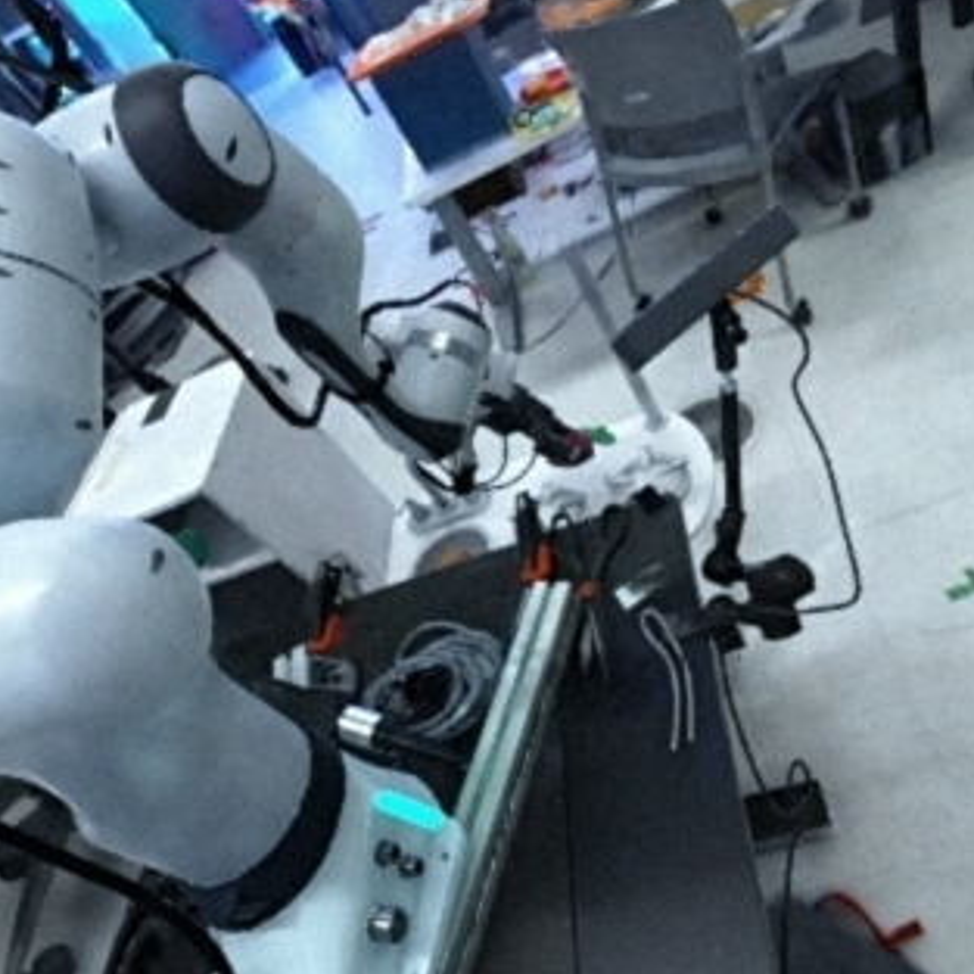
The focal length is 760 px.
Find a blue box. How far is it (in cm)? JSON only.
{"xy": [430, 88], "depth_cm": 195.3}
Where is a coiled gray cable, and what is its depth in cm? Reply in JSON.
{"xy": [468, 655], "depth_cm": 73.7}
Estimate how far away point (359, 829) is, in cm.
52.0
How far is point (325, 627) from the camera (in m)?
0.857
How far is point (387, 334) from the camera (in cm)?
87.2
